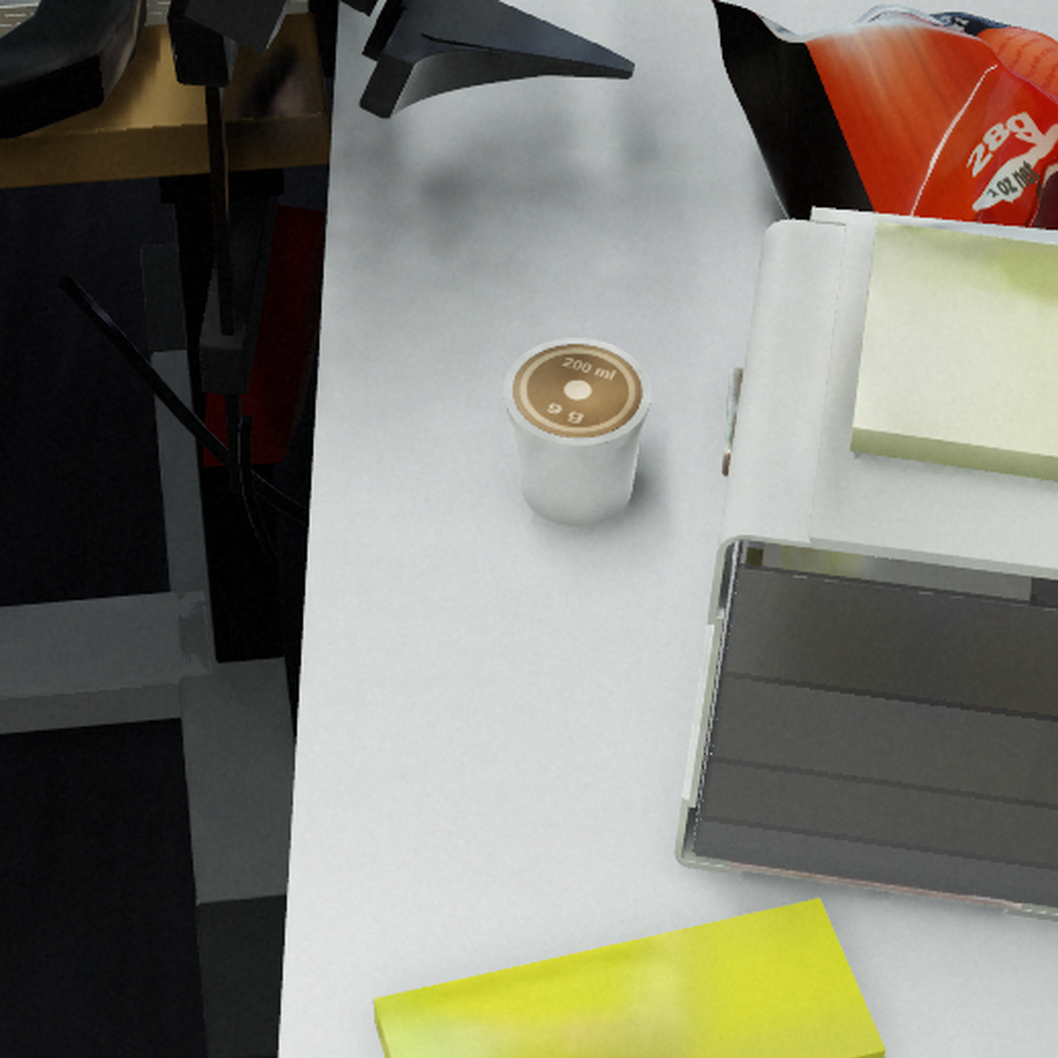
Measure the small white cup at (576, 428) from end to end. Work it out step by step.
Real size ≈ 5.9 cm
Endpoints: (576, 337), (576, 526)
Size in the image = 526 - 337 = 189 px
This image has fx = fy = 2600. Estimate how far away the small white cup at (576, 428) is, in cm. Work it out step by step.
Distance = focal length * real size / size in the image = 2600 * 5.9 / 189 = 81.2 cm
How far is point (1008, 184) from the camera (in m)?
0.808
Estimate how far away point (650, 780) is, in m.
0.765
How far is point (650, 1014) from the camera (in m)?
0.700
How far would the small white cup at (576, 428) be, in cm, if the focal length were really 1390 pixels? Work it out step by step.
Distance = focal length * real size / size in the image = 1390 * 5.9 / 189 = 43.4 cm
